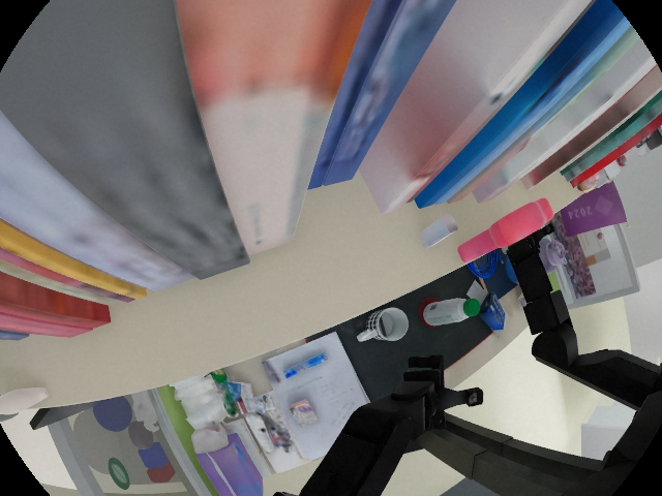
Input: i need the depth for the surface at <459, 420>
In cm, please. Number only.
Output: 63.3
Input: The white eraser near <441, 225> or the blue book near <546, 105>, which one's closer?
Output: blue book
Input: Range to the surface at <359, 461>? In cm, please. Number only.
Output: 21.5
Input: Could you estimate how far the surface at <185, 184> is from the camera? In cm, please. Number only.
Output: 6.2
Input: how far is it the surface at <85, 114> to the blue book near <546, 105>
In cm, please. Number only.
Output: 17.2
